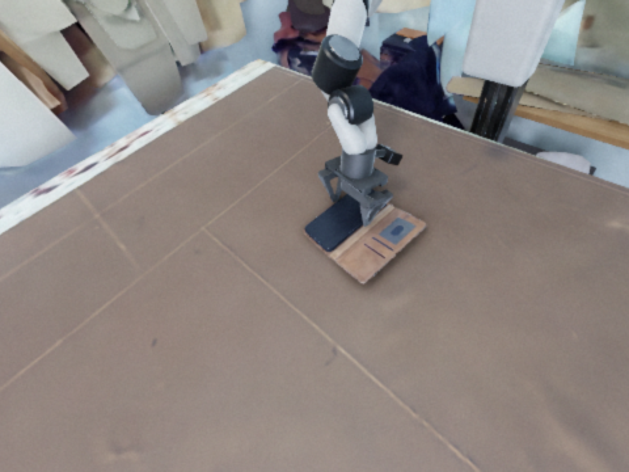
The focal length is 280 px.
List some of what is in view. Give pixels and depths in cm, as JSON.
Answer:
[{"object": "smartphone", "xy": [375, 251], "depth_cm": 50.3}]

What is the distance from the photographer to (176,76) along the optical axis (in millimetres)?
1495

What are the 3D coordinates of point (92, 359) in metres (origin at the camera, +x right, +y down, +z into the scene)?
(-0.363, 0.207, 0.520)

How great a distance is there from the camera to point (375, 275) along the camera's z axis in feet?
1.61

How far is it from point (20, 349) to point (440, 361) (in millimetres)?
716

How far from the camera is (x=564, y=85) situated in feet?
3.05

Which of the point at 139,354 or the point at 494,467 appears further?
the point at 139,354

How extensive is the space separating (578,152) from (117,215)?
6.193 ft

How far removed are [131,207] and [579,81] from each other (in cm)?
149.6

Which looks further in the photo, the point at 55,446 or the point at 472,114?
the point at 472,114

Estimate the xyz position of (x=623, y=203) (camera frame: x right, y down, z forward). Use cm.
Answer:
(57.7, -5.9, 46.1)

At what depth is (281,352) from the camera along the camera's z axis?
1.493 ft

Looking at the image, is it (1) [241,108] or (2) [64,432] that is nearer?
(2) [64,432]

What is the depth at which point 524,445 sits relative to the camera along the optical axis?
0.32 metres

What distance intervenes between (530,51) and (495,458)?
78.5 cm

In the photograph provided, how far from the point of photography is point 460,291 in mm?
442

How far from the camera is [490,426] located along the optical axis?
340 millimetres

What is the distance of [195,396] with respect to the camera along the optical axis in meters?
0.45
